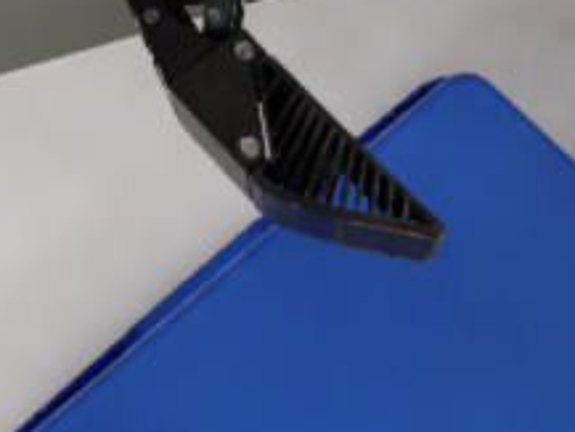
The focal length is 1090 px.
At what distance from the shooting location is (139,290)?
0.49m

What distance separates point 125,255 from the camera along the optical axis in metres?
0.50

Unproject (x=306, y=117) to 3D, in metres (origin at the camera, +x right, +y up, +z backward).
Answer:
(0.005, 0.024, -0.269)

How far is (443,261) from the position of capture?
15.97 inches

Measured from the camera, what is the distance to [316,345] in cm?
39.8

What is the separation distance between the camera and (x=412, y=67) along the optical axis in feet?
1.71

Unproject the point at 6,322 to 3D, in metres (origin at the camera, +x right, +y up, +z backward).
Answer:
(-0.124, -0.047, -0.493)

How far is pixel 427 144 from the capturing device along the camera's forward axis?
42.1 centimetres

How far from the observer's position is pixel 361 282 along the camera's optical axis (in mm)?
405

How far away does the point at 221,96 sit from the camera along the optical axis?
0.853 feet

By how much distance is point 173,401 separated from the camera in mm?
395
